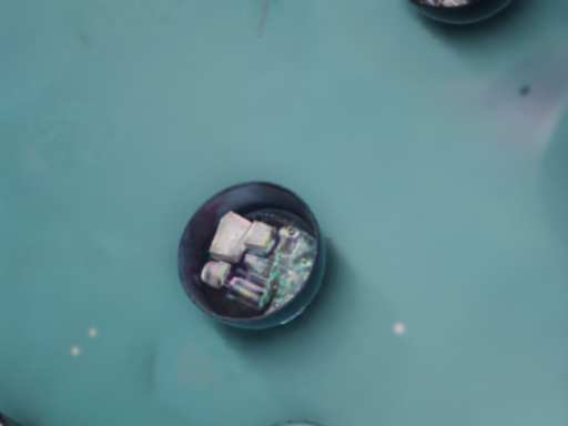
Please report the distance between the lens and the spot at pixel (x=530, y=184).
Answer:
74.2 cm
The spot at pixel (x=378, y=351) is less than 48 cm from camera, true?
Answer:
no
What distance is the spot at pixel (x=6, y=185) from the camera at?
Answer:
82.4 cm
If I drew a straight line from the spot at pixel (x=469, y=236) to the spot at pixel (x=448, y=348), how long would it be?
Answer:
4.9 cm
